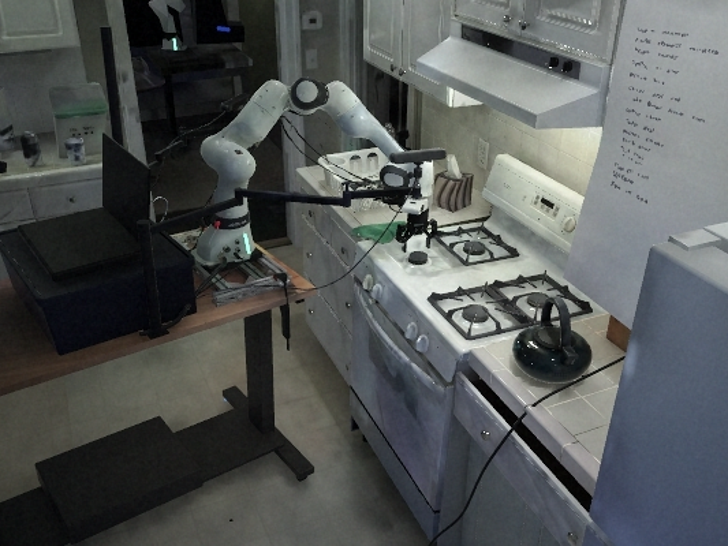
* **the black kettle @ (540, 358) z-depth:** 1.9 m
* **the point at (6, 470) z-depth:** 2.9 m
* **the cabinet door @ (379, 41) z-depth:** 3.0 m
